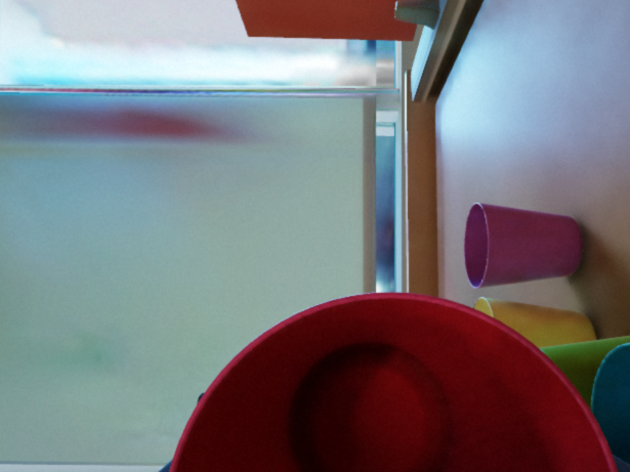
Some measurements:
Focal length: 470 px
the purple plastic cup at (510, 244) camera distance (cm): 38.4
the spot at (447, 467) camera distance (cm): 14.9
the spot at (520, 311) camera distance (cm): 37.3
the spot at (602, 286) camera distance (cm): 35.9
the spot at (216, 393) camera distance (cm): 8.8
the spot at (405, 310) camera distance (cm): 9.9
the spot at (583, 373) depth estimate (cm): 25.7
